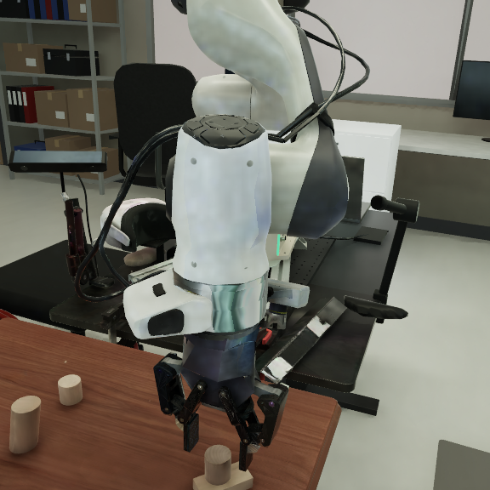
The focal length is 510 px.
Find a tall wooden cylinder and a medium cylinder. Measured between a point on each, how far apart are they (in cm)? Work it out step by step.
Tall wooden cylinder: pixel (29, 413), depth ~ 57.4 cm
Medium cylinder: pixel (216, 470), depth ~ 53.8 cm
Offset in the image plane ~ 22.2 cm
Depth offset = 57.4 - 53.8 = 3.6 cm
Distance = sqrt(offset in the image plane**2 + depth offset**2) = sqrt(22.2**2 + 3.6**2) = 22.5 cm
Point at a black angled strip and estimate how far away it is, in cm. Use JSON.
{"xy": [306, 330], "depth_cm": 92.4}
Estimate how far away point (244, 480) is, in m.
0.55
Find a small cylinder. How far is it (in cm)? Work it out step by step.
Location: (74, 383)
Opposite edges: (68, 375), (72, 404)
Apparent size = sqrt((72 - 68)**2 + (404 - 375)**2) = 29 px
True size ~ 3.9 cm
Depth = focal length * true size / apparent size = 510 * 3.9 / 29 = 68.6 cm
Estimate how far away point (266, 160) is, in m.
0.42
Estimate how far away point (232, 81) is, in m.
1.01
